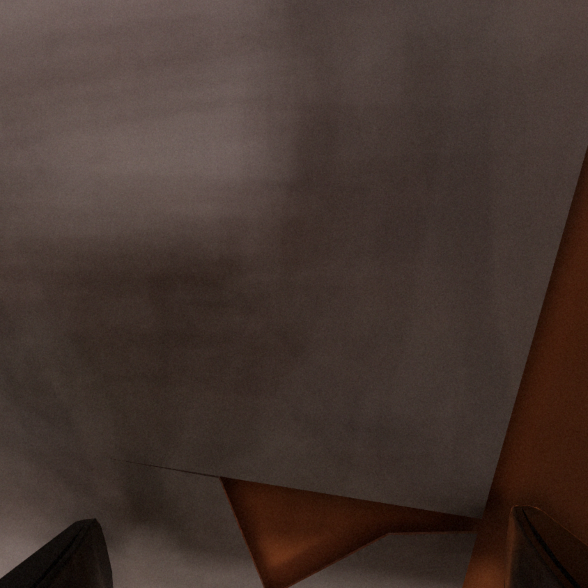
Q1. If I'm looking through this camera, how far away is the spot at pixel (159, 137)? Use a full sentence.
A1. The z-distance from the camera to the spot at pixel (159, 137) is 7.7 cm.

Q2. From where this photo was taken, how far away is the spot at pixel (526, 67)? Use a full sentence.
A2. The camera sees the spot at pixel (526, 67) at a depth of 6.7 cm.

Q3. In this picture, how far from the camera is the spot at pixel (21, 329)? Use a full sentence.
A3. Measured from the camera, the spot at pixel (21, 329) is 9.3 cm away.

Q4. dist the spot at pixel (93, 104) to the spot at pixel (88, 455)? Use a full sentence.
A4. From the spot at pixel (93, 104) to the spot at pixel (88, 455) it is 5.5 cm.

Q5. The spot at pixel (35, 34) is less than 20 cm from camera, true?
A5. Yes

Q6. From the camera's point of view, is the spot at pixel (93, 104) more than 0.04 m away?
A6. Yes

